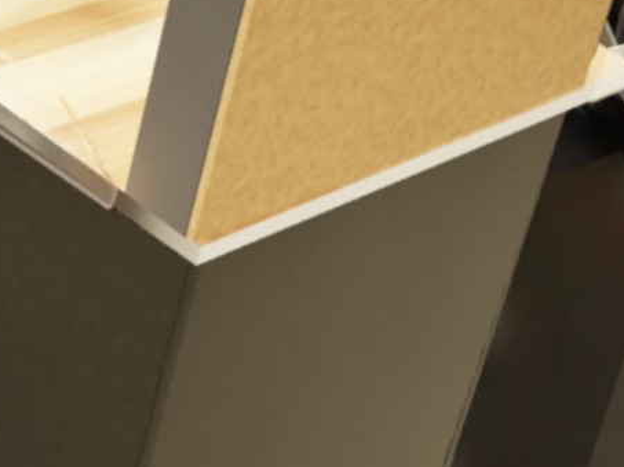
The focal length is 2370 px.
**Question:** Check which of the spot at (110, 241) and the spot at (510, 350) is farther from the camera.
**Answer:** The spot at (510, 350)

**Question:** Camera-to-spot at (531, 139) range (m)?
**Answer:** 1.40 metres

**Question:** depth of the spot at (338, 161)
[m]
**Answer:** 1.24 metres

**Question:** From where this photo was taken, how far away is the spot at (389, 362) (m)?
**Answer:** 1.42 metres

